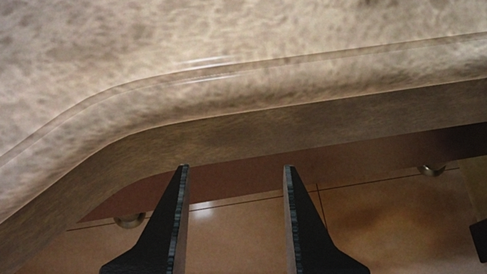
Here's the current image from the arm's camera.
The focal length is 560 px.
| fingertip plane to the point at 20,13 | 141 millimeters |
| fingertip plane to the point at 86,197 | 186 millimeters |
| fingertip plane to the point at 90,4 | 148 millimeters |
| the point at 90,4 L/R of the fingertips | left |
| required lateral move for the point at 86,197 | left |
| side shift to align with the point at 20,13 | 104 millimeters to the left |
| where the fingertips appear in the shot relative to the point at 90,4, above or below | below |
